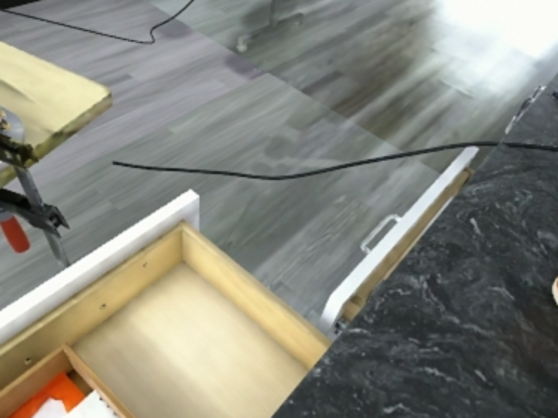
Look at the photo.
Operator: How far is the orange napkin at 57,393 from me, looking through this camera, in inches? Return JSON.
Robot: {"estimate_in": 19.1}
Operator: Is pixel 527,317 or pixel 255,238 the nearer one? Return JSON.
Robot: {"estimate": "pixel 527,317"}
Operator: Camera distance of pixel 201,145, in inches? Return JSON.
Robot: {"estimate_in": 74.8}
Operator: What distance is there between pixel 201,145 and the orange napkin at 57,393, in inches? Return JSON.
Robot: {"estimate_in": 59.1}
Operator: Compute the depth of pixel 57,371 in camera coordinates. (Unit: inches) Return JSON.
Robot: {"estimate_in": 19.1}
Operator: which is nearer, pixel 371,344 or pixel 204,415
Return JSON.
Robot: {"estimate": "pixel 371,344"}
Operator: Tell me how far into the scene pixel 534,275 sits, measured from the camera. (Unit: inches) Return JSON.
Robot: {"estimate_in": 20.8}
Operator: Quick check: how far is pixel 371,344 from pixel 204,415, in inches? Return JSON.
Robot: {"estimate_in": 8.8}
